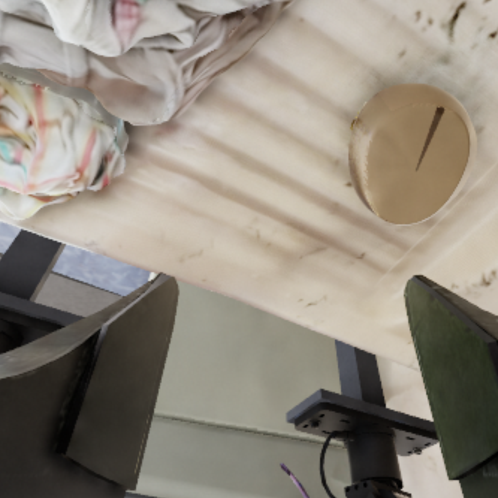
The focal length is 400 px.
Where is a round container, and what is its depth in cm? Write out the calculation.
Location: (400, 166)
Opposite edges: (412, 84), (412, 224)
Size in the image = 224 − 84 = 140 px
Real size ≈ 9.2 cm
Distance = focal length × real size ÷ size in the image = 400 × 9.2 ÷ 140 = 26.3 cm
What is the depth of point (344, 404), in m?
0.493
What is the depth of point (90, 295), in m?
1.757
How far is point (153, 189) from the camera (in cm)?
31.2
